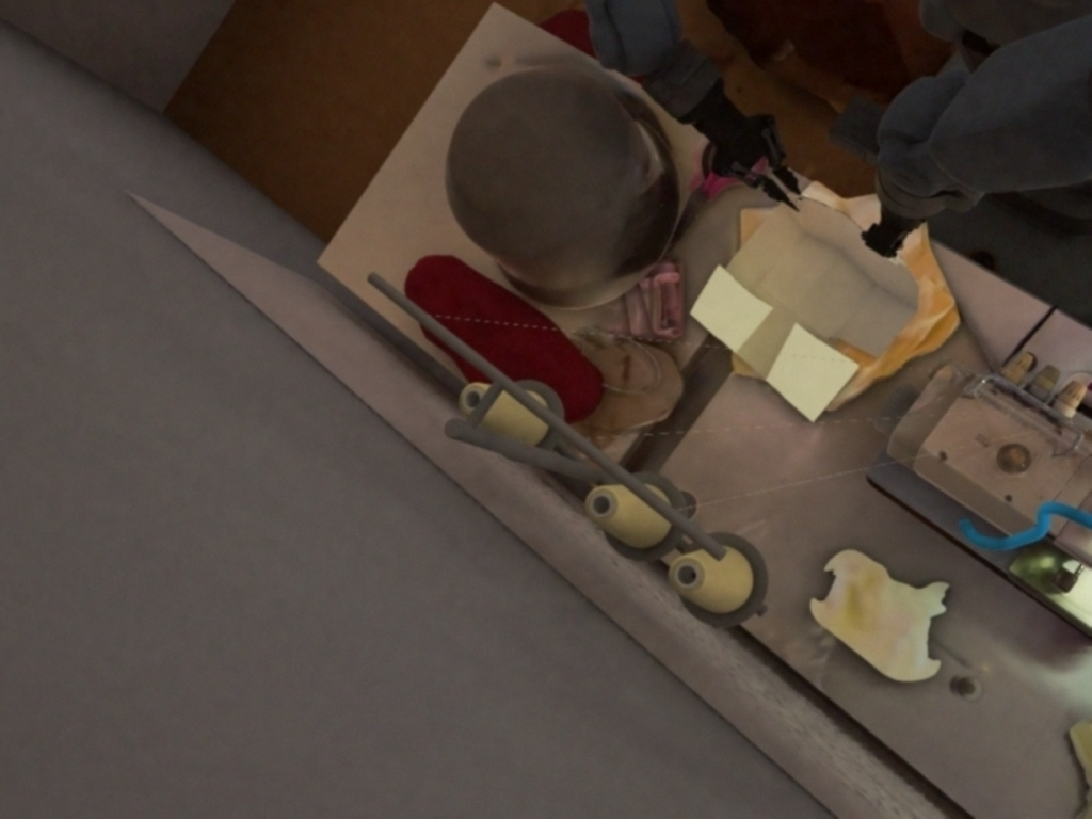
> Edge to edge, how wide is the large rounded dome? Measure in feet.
1.1 feet
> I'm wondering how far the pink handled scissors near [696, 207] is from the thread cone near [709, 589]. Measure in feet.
2.3 feet
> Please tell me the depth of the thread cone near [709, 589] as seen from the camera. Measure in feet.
2.9 feet
